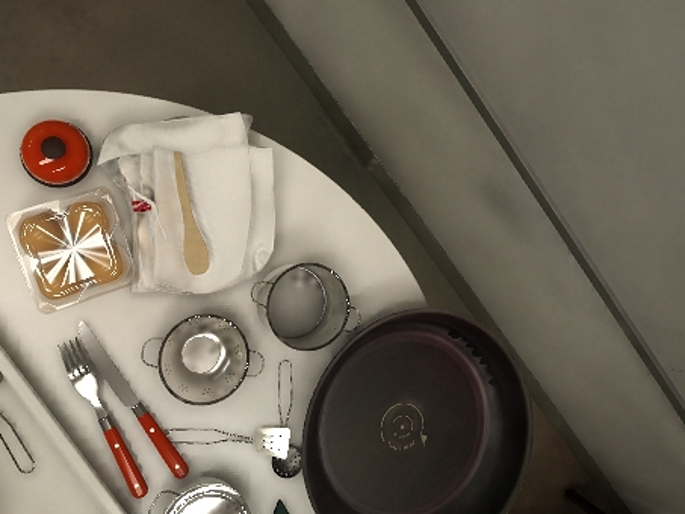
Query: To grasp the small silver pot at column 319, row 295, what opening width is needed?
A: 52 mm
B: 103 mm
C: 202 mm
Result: B
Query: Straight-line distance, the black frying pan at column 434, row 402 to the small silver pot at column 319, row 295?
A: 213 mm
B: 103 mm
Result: A
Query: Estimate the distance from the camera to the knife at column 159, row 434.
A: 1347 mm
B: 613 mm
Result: B
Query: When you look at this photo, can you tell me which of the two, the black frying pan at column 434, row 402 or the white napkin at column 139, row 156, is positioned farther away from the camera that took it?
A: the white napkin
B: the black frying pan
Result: B
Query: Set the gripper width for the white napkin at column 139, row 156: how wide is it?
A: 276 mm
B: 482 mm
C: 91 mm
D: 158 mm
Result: D
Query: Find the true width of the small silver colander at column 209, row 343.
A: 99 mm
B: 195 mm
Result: A
